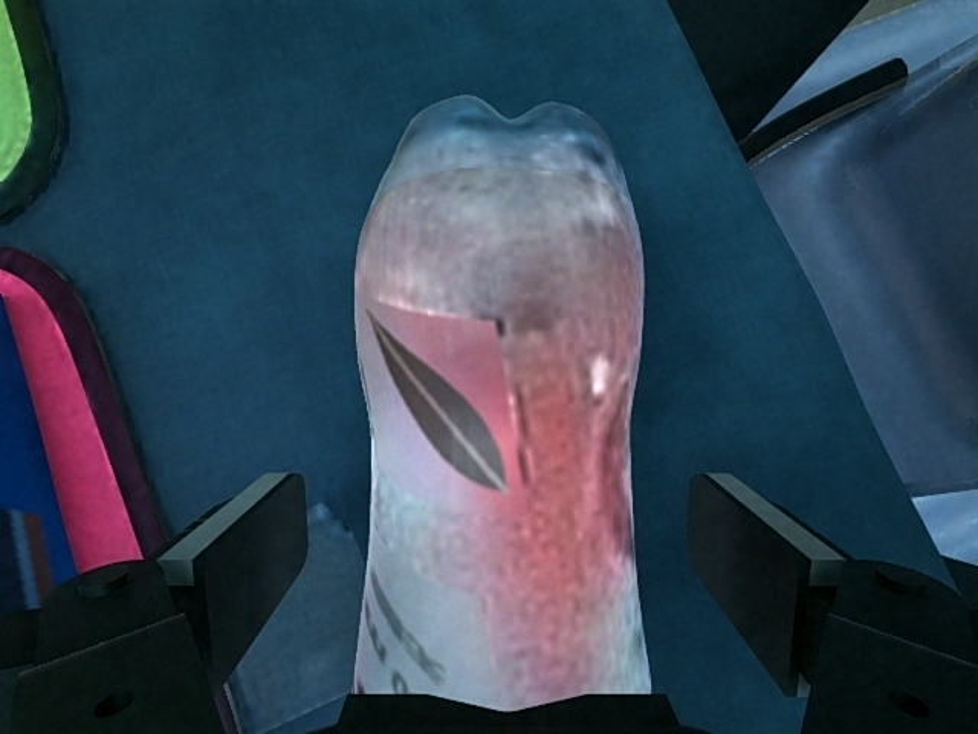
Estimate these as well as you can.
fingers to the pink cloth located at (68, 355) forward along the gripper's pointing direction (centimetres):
3.7
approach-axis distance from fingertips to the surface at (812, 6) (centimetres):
19.6
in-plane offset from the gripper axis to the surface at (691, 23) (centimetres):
10.9 right, 19.5 up
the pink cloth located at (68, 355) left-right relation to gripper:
left
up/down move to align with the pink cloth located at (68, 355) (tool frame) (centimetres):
3.0 up
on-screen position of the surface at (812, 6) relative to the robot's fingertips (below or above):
above
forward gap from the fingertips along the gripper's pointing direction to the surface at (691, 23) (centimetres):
17.9
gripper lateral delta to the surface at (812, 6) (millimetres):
185 right
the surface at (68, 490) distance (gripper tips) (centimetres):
12.8
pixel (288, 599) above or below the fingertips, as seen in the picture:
below
